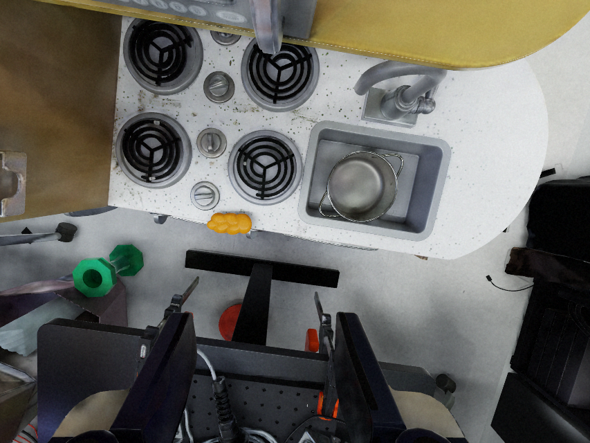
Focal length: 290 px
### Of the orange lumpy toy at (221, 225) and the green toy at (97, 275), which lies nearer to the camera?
the orange lumpy toy

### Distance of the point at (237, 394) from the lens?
roughly 0.415 m

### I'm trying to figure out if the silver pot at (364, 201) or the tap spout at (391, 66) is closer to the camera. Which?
the tap spout

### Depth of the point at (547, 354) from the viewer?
roughly 1.118 m

